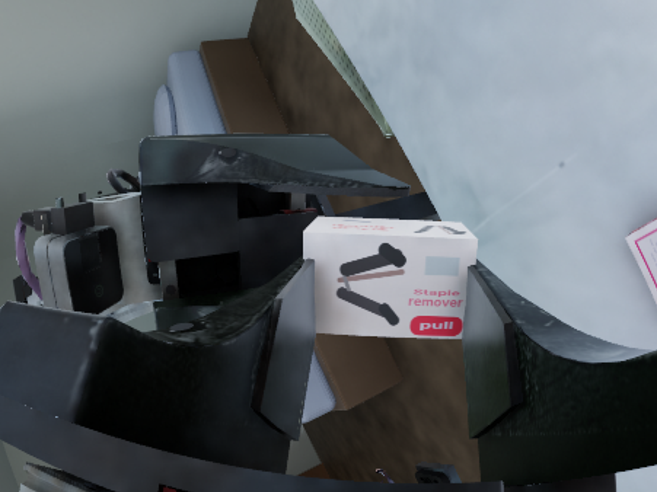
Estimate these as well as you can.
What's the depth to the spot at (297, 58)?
approximately 1719 millimeters
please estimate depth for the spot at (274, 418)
approximately 92 millimeters
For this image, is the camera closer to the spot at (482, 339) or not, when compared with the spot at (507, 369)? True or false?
false
